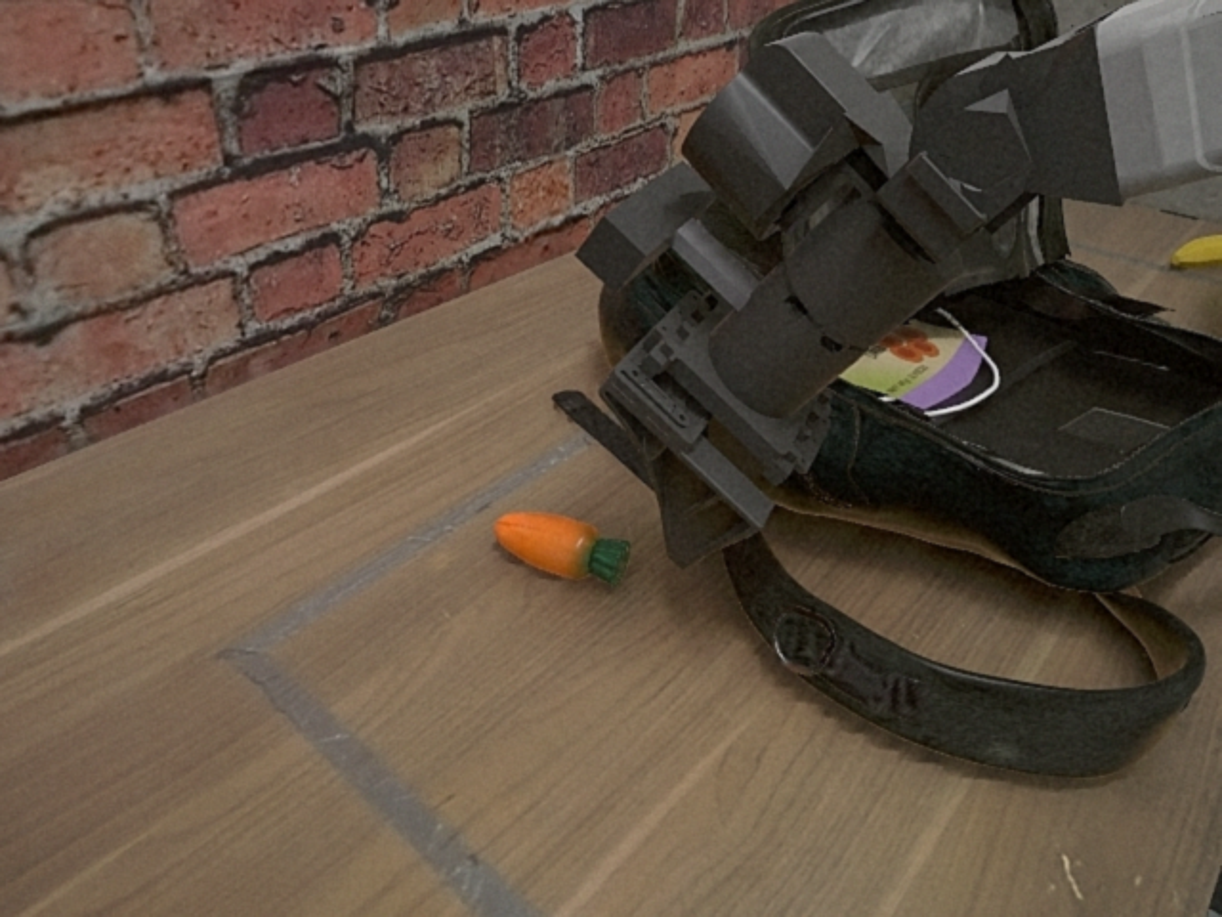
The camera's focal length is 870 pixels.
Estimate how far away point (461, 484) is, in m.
0.643
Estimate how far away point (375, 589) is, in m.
0.551
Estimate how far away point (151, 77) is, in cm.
58.2
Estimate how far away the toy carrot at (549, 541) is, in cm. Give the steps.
True span ≈ 9.1 cm
Edge pixels: (494, 525), (628, 565)
Apparent span = √((628 − 494)² + (565 − 525)²) = 140 px
Depth = focal length × true span ÷ apparent span = 870 × 9.1 ÷ 140 = 56.5 cm
